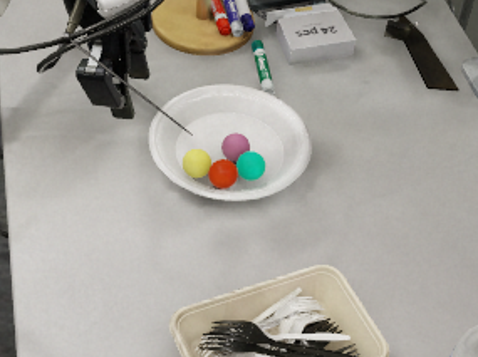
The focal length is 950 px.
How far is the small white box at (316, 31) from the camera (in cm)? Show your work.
Real size ≈ 11.5 cm
Edge pixels: (278, 38), (348, 27)
Size in the image = √((348 - 278)² + (38 - 27)²) = 71 px
Depth = focal length × real size / size in the image = 950 × 11.5 / 71 = 153.9 cm
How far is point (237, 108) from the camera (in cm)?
138.2
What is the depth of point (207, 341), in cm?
108.8
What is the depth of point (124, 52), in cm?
86.9
